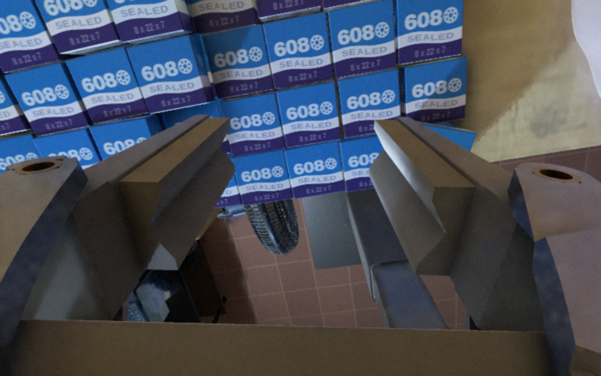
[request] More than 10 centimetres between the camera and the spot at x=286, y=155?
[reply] yes
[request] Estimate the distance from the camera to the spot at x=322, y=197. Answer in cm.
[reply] 140.9 centimetres
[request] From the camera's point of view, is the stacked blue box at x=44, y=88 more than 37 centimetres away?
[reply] no
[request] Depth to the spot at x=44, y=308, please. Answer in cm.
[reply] 5.2 centimetres
